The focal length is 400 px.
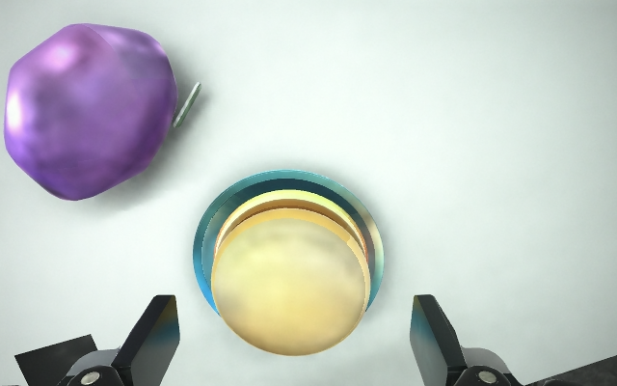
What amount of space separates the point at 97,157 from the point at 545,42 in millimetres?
227

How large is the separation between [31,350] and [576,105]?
0.334 m

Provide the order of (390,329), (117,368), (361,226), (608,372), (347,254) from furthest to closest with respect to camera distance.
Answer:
(608,372) > (390,329) > (361,226) > (347,254) > (117,368)

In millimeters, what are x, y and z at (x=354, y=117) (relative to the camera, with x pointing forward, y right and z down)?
(215, 25, -41)

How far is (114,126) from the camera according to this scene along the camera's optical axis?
16.3 cm

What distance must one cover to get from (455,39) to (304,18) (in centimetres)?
8.0

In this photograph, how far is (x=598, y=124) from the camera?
0.216 meters

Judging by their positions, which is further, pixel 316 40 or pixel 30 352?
pixel 30 352

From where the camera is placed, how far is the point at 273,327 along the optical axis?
15.8cm

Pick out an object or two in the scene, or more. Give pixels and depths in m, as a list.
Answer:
- purple toy [105, 125]: 0.161 m

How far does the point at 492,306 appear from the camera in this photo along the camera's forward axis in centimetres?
22.9

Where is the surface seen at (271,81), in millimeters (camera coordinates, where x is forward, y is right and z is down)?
(212, -20, -59)

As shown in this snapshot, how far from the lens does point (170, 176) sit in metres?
0.218

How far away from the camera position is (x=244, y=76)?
21.2cm

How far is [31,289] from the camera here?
22.6 centimetres

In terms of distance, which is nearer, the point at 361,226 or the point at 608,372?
the point at 361,226

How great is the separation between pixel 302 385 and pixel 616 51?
0.252 m

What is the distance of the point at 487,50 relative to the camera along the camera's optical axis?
0.211m
